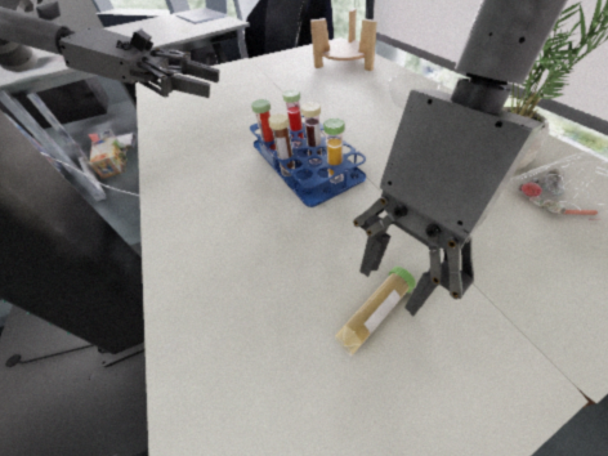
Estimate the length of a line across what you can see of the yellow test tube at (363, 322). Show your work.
True span ≈ 10.8 cm
Edges: (342, 347), (401, 277)
Span in the image = √((401 - 342)² + (347 - 277)²) = 92 px
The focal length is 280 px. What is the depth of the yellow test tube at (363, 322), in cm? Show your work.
Depth = focal length · true span / span in the image = 280 · 10.8 / 92 = 32.9 cm
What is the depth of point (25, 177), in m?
0.395
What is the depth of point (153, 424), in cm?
27.7
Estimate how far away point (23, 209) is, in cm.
37.7
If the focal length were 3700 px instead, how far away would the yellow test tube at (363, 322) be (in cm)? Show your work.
Depth = focal length · true span / span in the image = 3700 · 10.8 / 92 = 434.3 cm
